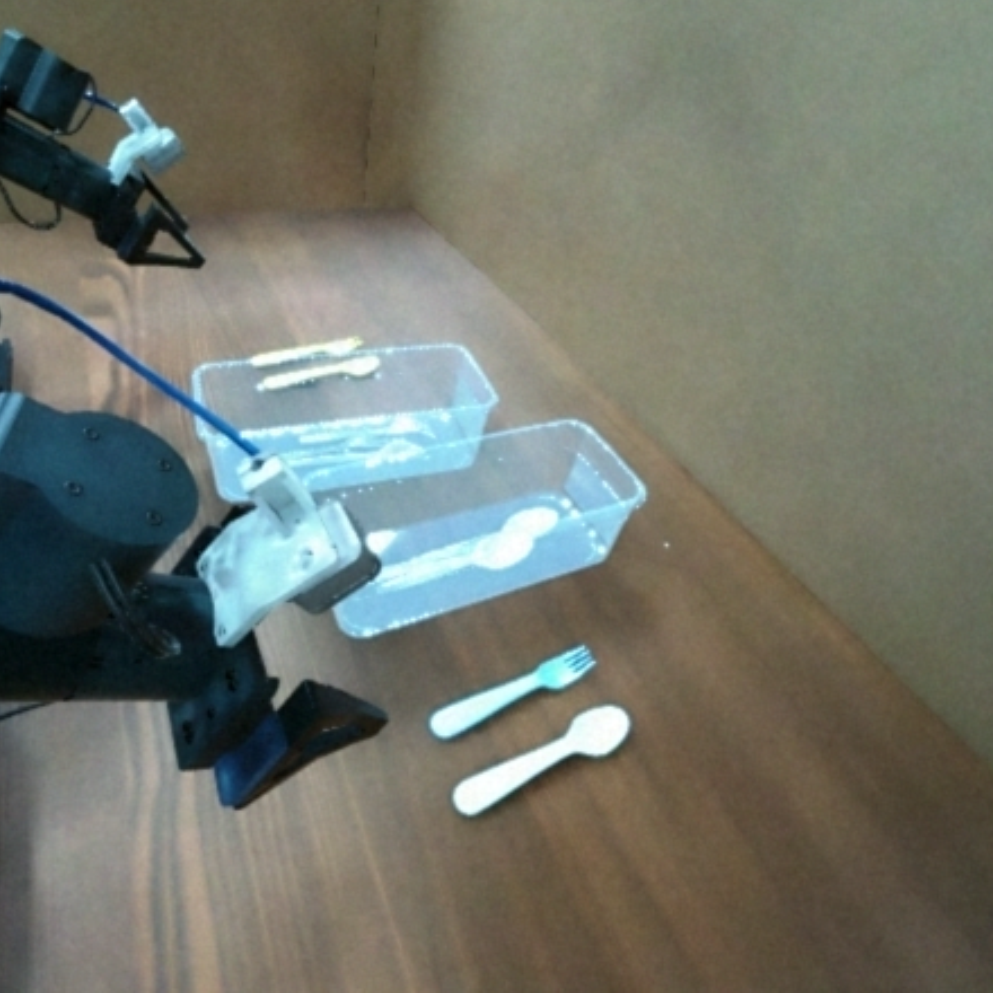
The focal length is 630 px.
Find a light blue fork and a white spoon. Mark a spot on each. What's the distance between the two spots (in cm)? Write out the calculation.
Light blue fork: at (459, 716), depth ≈ 51.6 cm
White spoon: at (601, 727), depth ≈ 52.7 cm
Gap across the image ≈ 11.9 cm
Depth gap = 52.7 − 51.6 = 1.1 cm
Distance = √(gap across the image² + depth gap²) = √(11.9² + 1.1²) = 12.0 cm
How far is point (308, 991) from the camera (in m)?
0.38
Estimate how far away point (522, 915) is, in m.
0.43
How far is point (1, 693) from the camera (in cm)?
23.5
